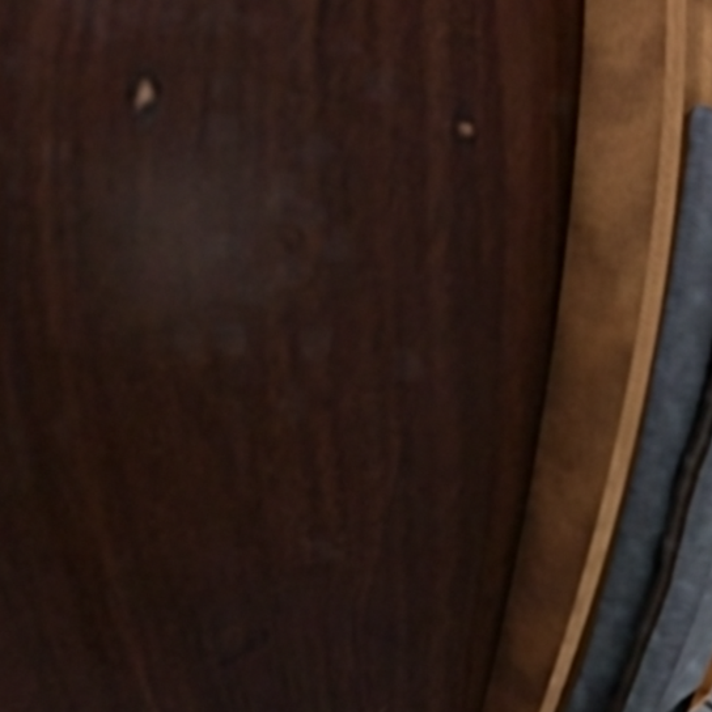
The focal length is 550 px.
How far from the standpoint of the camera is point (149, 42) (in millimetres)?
78

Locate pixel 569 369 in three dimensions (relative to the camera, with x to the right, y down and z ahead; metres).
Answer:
(0.053, 0.002, 0.130)

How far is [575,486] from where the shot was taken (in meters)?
0.129

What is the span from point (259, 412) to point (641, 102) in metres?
0.107

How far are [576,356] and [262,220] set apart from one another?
0.081m

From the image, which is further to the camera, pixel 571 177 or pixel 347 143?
pixel 571 177

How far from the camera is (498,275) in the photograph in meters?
0.122

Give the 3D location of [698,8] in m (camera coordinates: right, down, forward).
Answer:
(0.097, -0.113, 0.122)

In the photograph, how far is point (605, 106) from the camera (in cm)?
11.4

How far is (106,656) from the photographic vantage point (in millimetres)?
96

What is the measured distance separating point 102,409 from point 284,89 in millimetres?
64

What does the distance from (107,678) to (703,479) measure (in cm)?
15.5

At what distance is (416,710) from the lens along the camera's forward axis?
0.147 m

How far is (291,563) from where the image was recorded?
0.372 ft

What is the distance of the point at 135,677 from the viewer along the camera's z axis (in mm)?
100

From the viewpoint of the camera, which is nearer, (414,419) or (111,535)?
(111,535)

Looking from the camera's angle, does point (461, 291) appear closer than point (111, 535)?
No
